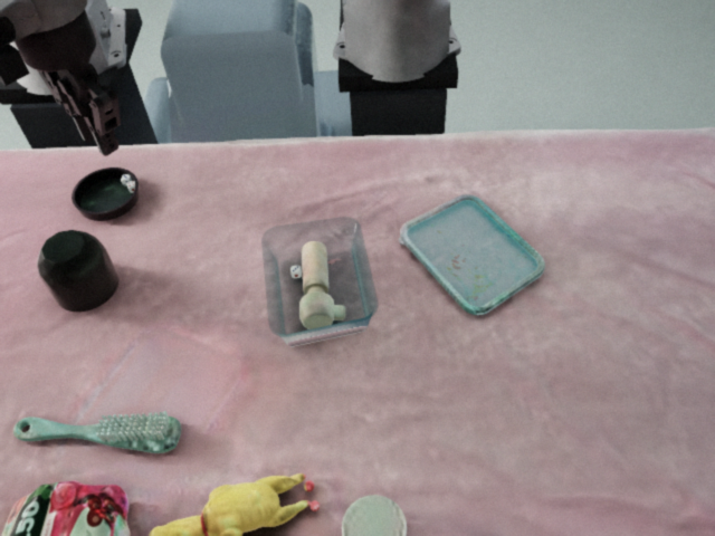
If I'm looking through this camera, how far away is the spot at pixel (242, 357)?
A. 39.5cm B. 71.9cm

B

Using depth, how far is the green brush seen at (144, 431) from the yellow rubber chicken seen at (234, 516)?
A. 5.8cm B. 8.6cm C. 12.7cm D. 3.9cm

C

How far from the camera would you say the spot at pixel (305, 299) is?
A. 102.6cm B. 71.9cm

B

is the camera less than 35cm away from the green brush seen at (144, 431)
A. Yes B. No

B

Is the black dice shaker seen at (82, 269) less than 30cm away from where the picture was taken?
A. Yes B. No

B

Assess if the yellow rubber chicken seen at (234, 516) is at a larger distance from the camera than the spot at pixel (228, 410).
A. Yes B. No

B

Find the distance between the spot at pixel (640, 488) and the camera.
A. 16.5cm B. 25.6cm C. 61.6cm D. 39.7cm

C

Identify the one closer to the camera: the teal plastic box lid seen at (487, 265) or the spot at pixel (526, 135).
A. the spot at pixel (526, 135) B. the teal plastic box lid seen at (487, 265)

B

